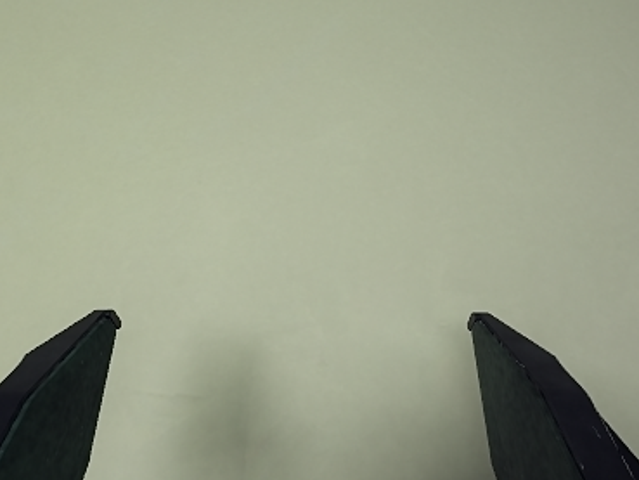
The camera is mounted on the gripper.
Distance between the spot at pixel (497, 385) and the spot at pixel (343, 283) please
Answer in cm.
8.1
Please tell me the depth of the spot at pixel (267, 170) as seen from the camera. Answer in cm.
18.7
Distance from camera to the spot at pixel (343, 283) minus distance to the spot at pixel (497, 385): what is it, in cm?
7.6
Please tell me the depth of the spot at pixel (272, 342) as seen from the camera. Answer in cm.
14.9
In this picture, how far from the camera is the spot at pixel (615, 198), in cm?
17.7
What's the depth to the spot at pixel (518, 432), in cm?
7.6
